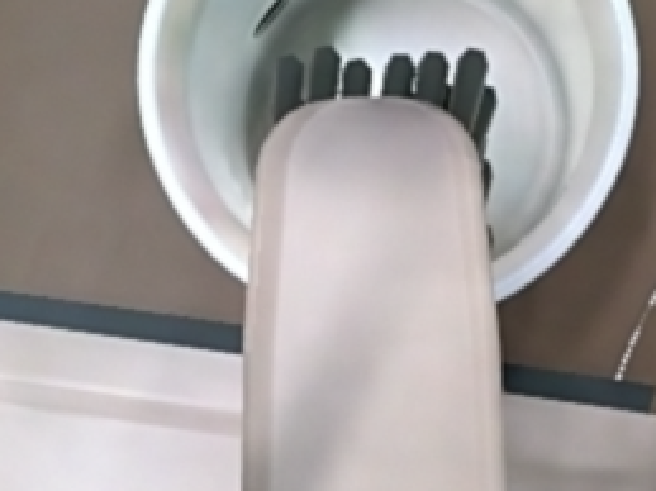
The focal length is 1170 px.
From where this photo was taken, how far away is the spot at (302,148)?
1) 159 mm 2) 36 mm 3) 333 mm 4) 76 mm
1
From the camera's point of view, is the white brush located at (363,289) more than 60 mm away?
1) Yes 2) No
1
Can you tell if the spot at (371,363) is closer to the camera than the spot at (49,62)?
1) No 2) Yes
2
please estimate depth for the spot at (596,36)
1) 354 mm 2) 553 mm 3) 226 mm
3
